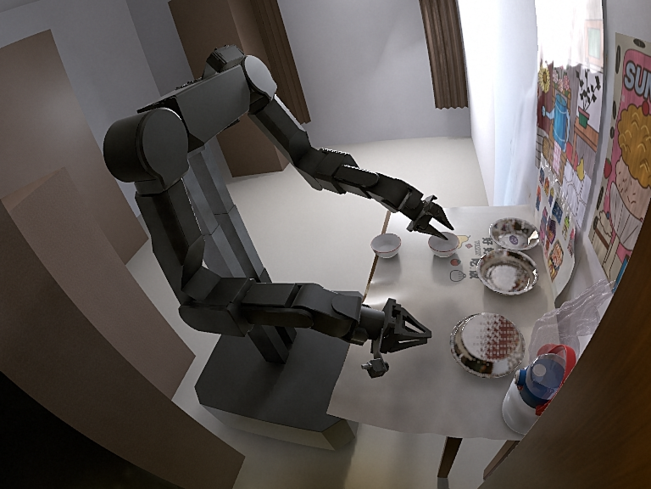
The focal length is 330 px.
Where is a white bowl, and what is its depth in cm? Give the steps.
Location: (381, 245)
Endpoints: (371, 245), (400, 245)
Apparent size = 400 - 371 = 29 px
True size ~ 8.4 cm
Distance = focal length * true size / apparent size = 330 * 8.4 / 29 = 95.6 cm
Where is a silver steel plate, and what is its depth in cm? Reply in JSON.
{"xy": [507, 281], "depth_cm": 73.2}
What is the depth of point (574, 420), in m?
0.218
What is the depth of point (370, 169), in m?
2.715
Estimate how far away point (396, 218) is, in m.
1.047
